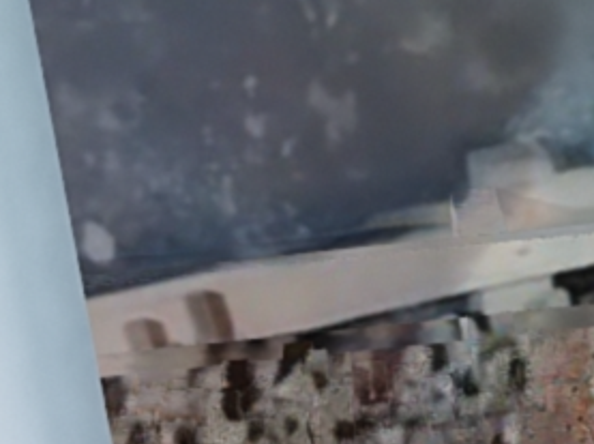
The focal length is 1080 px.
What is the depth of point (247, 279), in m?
1.001
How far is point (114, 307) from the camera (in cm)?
101.0
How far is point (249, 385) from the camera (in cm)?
101.2
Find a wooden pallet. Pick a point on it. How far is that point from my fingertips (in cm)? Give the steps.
Where the fingertips would meet: pixel (410, 325), depth: about 7.3 cm
Wooden pallet: pixel (236, 294), depth: about 100.7 cm
Ahead = object depth - fingertip depth = 100.7 - 7.3 = 93.4 cm
Right of the fingertips: about -9.5 cm
Down from the fingertips: about 12.2 cm
Straight-line distance = sqrt(ahead^2 + right^2 + down^2) = sqrt(93.4^2 + (-9.5)^2 + 12.2^2) = 94.7 cm
